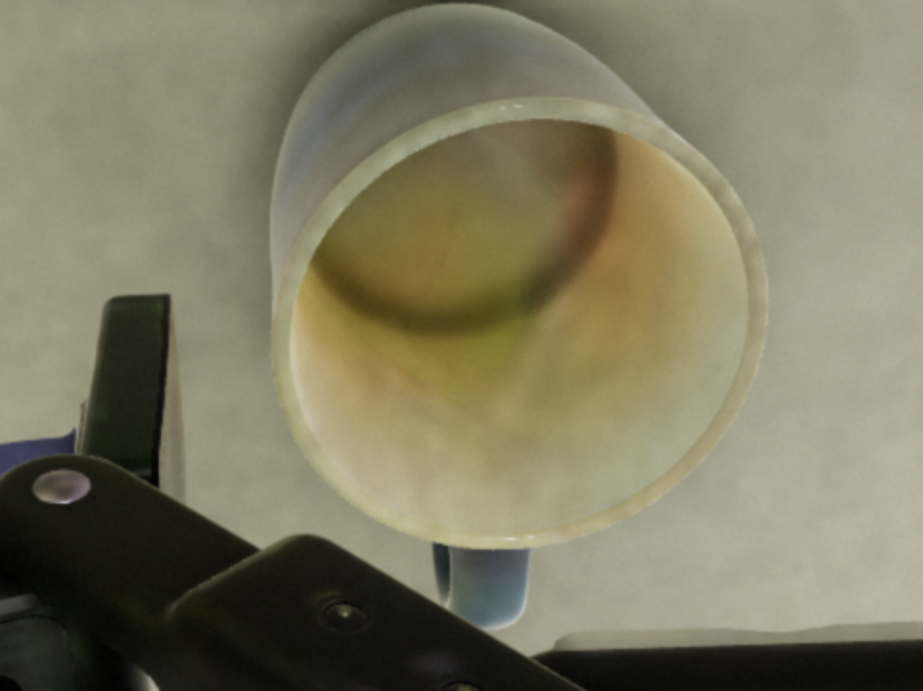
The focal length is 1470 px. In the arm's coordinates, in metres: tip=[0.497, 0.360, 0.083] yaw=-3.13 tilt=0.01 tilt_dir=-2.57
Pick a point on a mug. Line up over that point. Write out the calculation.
Mug: at (452, 157)
Going straight down, the gripper lands at: (465, 124)
Error right in the picture ~ -0.001 m
Error up in the picture ~ -0.005 m
Picture right, in the arm's axes = (cos(yaw), sin(yaw)) = (cos(-3.13), sin(-3.13)) = (-1.000, -0.012)
Picture up, in the arm's axes = (-sin(yaw), cos(yaw)) = (0.012, -1.000)
Move = error right * picture right + error up * picture up = -0.001 * (-1.000, -0.012) + (-0.005) * (0.012, -1.000) = (0.001, 0.005) m
New position = tip + move = (0.497, 0.360) + (0.001, 0.005) = (0.498, 0.365) m
Distance to move = sqrt(0.001**2 + 0.005**2) = 0.005 m
Lined up already (within 0.02 m)? 0.005 < 0.02, so yes
